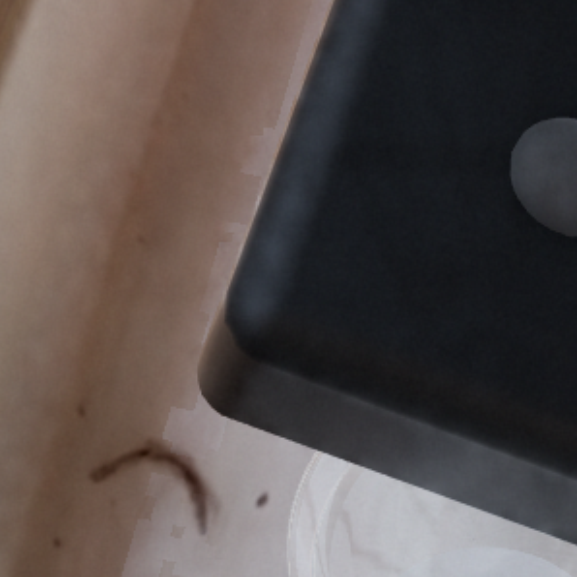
**Depth to the spot at pixel (334, 163), please. Answer in mm. Reply in plain English.**
The spot at pixel (334, 163) is at a depth of 108 mm.

**What is the distance between the camera and the spot at pixel (262, 349) in mm? Reply in plain English.**
The distance between the camera and the spot at pixel (262, 349) comes out to 104 mm.

**Compute the depth of the spot at pixel (488, 171) in camera coordinates. Answer in mm. Reply in plain English.**
The camera depth at the spot at pixel (488, 171) is 110 mm.

**Is the spot at pixel (353, 341) less than 200 mm away from where the picture was taken? Write 1 for yes and 0 for no.**
1

**Give me the range from the camera to the spot at pixel (386, 37). Answer in mm. Reply in plain English.**
The depth of the spot at pixel (386, 37) is 112 mm.

**I'd like to know the distance between the spot at pixel (386, 37) and the spot at pixel (488, 171). Answer in mm. Reply in plain English.**
A straight line from the spot at pixel (386, 37) to the spot at pixel (488, 171) would be 13 mm long.

**Please report the distance between the lens and the spot at pixel (541, 37). Answer in mm. Reply in plain English.**
In this image, the depth of the spot at pixel (541, 37) is roughly 114 mm.

